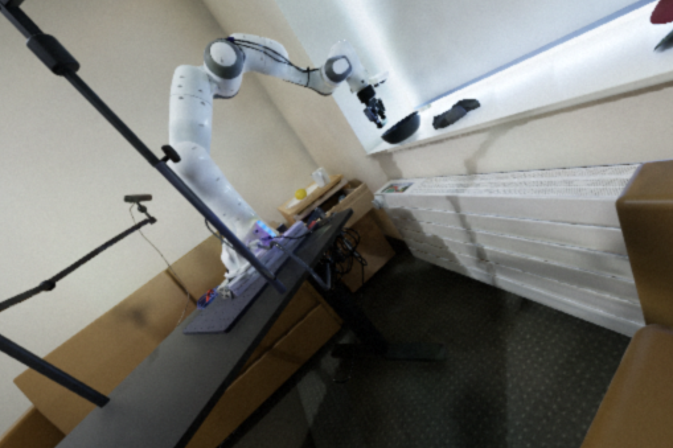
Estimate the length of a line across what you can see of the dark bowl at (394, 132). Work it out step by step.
Physical size ≈ 16.0 cm
Opposite edges: (386, 141), (420, 118)
Size in the image = √((420 - 386)² + (141 - 118)²) = 41 px
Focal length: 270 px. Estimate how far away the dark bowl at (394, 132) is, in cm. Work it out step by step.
Depth = focal length · physical size / size in the image = 270 · 16.0 / 41 = 105.4 cm
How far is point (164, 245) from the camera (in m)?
1.877
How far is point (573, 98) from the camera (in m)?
0.536
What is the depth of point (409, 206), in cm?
115.7
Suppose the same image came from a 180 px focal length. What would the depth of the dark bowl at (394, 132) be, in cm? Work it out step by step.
Depth = focal length · physical size / size in the image = 180 · 16.0 / 41 = 70.2 cm
